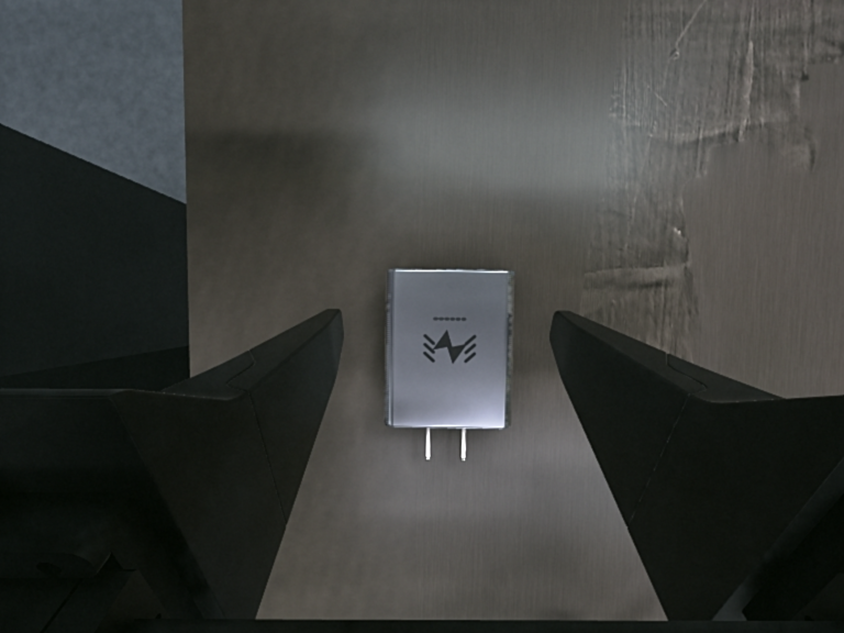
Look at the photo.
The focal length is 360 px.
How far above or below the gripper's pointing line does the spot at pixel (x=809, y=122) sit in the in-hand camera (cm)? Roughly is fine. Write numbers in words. Up six centimetres.
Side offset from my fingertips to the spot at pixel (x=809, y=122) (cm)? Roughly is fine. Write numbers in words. Right fourteen centimetres.
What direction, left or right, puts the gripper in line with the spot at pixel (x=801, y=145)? Right.
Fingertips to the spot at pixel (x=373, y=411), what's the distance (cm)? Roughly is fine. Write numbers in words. Five centimetres.
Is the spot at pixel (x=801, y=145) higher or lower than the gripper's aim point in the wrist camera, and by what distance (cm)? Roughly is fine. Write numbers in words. Up five centimetres.
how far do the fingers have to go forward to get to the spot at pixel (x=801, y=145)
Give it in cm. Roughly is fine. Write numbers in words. Six centimetres.
